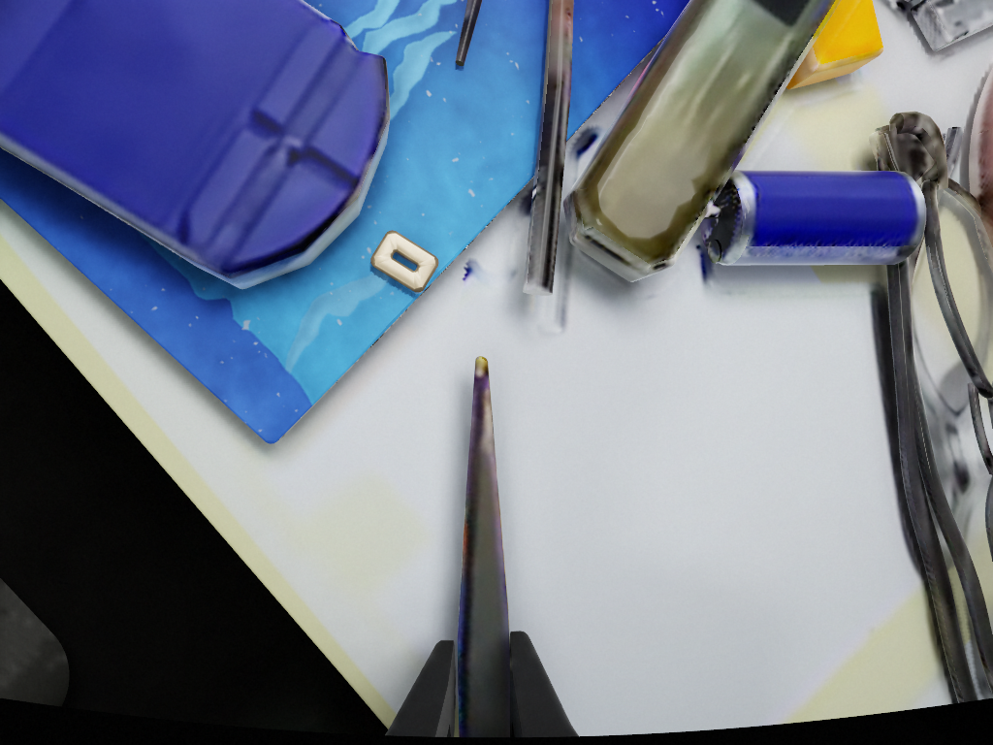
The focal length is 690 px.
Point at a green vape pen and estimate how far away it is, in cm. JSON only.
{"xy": [632, 194], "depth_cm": 13.7}
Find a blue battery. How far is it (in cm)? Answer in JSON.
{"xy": [769, 231], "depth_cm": 14.4}
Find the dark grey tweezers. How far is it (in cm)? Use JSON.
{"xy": [490, 625], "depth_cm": 13.5}
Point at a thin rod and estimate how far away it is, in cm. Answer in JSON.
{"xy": [558, 42], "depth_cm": 14.0}
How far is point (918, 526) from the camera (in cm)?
16.7
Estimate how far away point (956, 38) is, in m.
0.168
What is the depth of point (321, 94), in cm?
12.1
